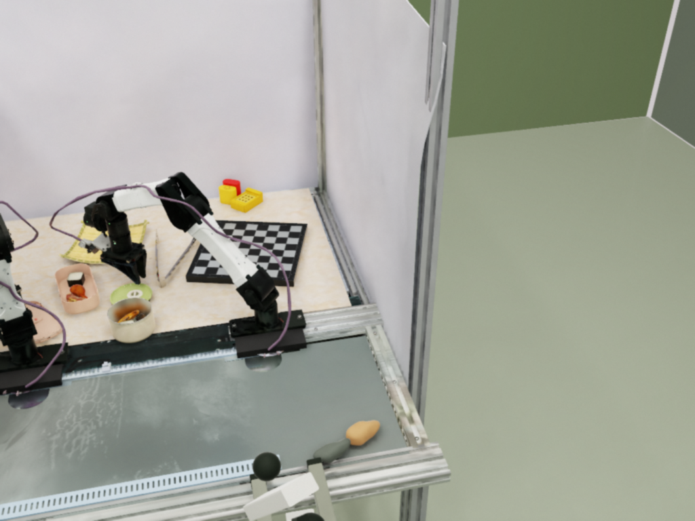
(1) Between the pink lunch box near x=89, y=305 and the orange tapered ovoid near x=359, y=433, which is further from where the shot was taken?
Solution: the pink lunch box
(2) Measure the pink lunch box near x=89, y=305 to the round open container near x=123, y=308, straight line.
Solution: ~0.12 m
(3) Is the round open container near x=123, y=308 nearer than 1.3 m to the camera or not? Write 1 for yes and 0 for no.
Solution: 0
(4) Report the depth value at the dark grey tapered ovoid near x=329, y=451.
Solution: ~1.54 m
